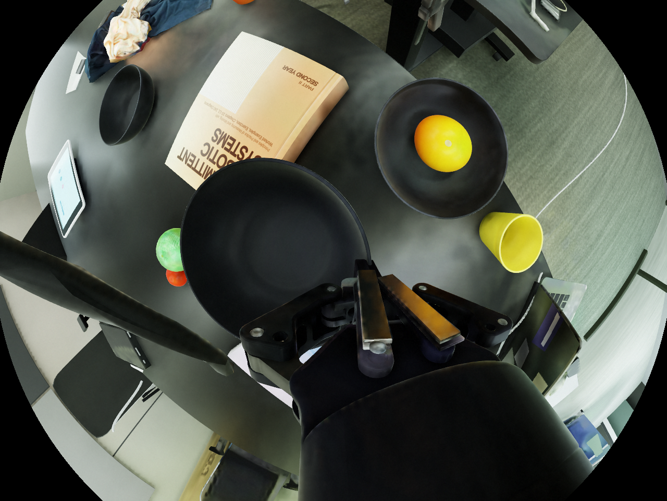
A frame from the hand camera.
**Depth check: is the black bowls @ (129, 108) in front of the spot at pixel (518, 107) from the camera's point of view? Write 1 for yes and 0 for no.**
1

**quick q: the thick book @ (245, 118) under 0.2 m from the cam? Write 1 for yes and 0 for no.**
0

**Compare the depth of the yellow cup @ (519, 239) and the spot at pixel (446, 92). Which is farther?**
yellow cup @ (519, 239)

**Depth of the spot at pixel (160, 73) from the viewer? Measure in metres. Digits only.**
0.287

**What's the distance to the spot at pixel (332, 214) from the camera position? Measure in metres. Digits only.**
0.201

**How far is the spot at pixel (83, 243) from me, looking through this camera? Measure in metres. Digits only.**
0.466

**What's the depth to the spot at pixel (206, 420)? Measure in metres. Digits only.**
0.643

